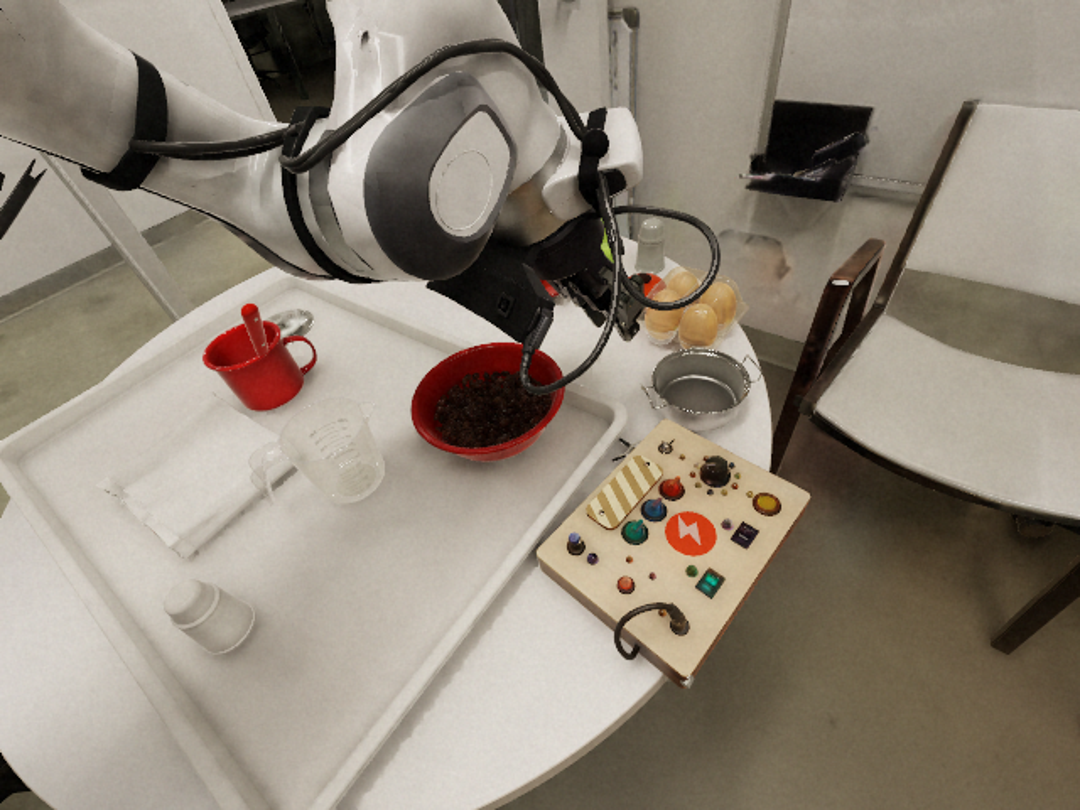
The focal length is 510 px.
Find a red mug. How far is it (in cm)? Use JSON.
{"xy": [277, 368], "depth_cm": 61.6}
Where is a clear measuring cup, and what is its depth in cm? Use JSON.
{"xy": [341, 427], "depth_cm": 53.8}
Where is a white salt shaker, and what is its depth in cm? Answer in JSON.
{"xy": [221, 611], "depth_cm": 41.5}
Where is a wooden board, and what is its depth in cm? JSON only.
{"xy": [721, 542], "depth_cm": 41.9}
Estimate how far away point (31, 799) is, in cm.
103.9
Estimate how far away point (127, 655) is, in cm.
41.7
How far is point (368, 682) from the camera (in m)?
0.403
